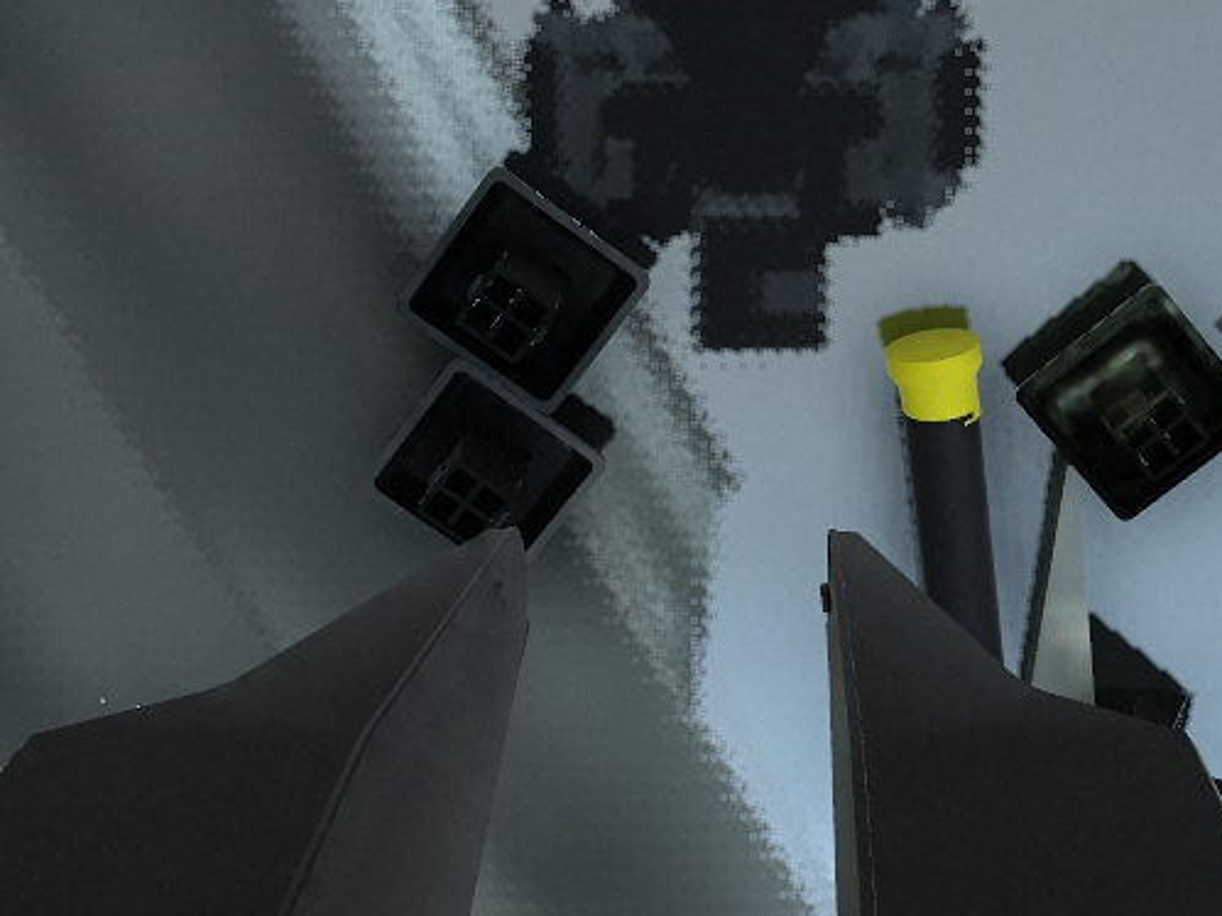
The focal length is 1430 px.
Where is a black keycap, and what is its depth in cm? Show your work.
Position in the image: (466, 420)
Edges: (407, 418), (558, 526)
Apparent size = √((558 - 407)² + (526 - 418)²) = 186 px
True size ≈ 1.7 cm
Depth = focal length × true size / apparent size = 1430 × 1.7 / 186 = 13.1 cm
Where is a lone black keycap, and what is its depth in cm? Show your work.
Position in the image: (1159, 397)
Edges: (1068, 461), (1210, 348)
Apparent size = √((1210 - 1068)² + (461 - 348)²) = 181 px
True size ≈ 1.7 cm
Depth = focal length × true size / apparent size = 1430 × 1.7 / 181 = 13.4 cm
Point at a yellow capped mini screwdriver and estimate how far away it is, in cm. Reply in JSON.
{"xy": [939, 366], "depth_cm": 12.7}
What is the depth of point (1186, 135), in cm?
13.0
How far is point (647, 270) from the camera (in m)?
0.134
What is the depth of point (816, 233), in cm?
13.2
